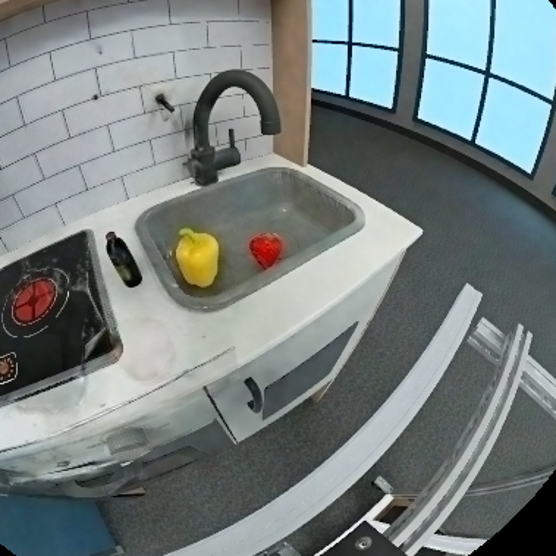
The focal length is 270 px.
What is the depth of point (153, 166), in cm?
34.7
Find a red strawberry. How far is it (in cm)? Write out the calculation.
Pixel: (266, 250)
Endpoints: (253, 256), (283, 242)
Apparent size = sqrt((283 - 253)^2 + (256 - 242)^2) = 33 px
True size ≈ 3.9 cm
Depth = focal length * true size / apparent size = 270 * 3.9 / 33 = 31.9 cm
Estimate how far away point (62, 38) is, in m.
0.190
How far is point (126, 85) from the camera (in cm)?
26.7
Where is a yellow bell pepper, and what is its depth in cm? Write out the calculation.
Pixel: (191, 254)
Endpoints: (194, 284), (198, 233)
Apparent size = sqrt((198 - 194)^2 + (284 - 233)^2) = 51 px
True size ≈ 5.8 cm
Depth = focal length * true size / apparent size = 270 * 5.8 / 51 = 30.7 cm
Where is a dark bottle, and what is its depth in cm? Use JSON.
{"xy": [122, 266], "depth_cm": 20.8}
